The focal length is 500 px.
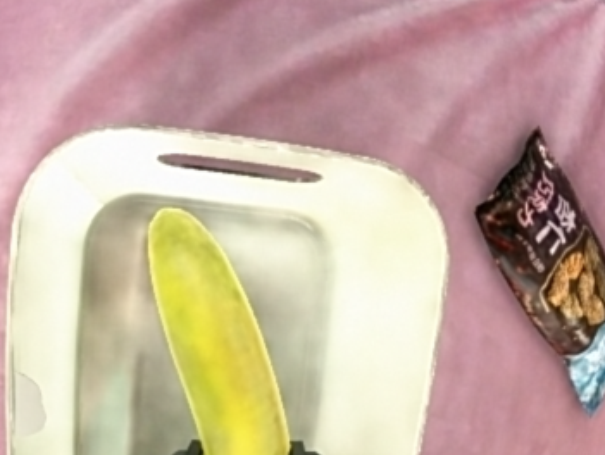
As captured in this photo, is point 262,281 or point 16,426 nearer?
point 16,426

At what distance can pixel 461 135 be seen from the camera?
1.076 ft

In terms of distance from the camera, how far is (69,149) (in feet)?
0.51

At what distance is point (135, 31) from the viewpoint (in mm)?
266

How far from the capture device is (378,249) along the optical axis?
0.787 feet

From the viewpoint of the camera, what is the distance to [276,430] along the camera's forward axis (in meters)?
0.17

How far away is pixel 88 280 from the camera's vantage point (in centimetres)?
25.2

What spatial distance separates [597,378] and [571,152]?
178 millimetres

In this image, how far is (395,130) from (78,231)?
0.20 metres

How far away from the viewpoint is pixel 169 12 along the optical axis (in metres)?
0.27

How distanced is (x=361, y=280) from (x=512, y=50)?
0.739ft

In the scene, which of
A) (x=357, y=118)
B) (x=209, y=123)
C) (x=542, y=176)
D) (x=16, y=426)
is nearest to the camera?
(x=16, y=426)

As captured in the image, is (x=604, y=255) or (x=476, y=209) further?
(x=604, y=255)

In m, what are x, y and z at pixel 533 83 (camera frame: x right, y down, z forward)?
(0.178, -0.112, 0.352)

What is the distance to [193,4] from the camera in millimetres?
277

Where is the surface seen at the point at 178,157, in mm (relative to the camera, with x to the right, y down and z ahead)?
(-69, -40, 274)

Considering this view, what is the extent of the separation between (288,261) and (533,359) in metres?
0.20
